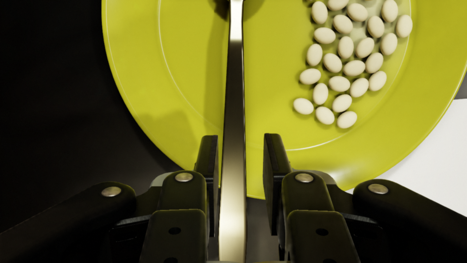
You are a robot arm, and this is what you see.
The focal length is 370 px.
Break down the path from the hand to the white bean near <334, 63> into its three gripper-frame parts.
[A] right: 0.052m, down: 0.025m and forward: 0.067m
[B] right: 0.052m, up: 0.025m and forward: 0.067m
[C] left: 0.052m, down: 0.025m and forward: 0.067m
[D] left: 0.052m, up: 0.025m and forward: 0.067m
[B] right: 0.052m, up: 0.025m and forward: 0.067m
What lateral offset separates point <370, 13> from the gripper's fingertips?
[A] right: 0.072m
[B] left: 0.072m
[A] right: 0.072m
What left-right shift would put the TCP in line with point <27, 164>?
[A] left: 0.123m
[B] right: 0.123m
[A] left: 0.123m
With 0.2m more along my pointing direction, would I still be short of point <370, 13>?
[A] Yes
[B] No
[B] No
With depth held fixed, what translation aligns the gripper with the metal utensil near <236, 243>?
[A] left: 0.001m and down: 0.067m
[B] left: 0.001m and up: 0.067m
[A] left: 0.001m and down: 0.067m
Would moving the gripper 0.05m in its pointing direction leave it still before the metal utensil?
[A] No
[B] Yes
[A] No
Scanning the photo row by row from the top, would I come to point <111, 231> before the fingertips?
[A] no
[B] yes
[A] no
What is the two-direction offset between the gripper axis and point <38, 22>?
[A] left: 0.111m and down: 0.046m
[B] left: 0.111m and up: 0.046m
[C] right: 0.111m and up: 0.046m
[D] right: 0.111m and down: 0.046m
[B] left: 0.111m and up: 0.046m
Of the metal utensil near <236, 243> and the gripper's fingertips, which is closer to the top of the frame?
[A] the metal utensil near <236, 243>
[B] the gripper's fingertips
[B] the gripper's fingertips
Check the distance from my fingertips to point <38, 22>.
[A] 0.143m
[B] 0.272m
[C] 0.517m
[A] 0.143m
